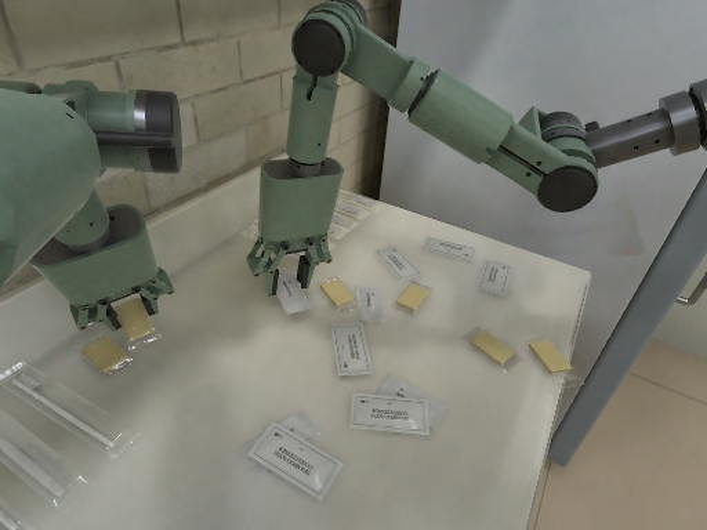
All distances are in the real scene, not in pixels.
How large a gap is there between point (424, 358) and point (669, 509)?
1.252 metres

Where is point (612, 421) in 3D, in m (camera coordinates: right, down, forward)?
(0.904, 0.547, 1.561)

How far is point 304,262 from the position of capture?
0.644m

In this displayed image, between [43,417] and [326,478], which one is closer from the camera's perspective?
[326,478]

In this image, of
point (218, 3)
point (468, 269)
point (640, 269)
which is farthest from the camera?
point (640, 269)

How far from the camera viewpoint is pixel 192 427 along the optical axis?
1.662ft

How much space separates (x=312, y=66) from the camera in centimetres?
43.5

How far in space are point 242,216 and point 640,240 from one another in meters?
0.802

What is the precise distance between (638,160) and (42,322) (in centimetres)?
101.5

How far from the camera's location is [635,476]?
1.402 meters

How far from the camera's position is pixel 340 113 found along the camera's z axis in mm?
1034

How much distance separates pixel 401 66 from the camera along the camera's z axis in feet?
1.497

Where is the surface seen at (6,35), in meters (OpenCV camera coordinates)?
(-0.341, -0.226, 0.439)

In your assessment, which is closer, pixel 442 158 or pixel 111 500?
pixel 111 500

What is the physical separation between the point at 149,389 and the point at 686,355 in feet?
6.870

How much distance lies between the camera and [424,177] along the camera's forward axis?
43.46 inches

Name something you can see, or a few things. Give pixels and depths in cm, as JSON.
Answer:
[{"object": "clear toothbrush packet", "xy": [115, 439], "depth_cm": 47.6}, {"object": "beige soap packet", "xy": [112, 354], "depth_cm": 57.1}, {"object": "white toothpaste packet", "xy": [290, 301], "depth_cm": 63.6}]

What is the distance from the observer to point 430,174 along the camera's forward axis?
43.01 inches
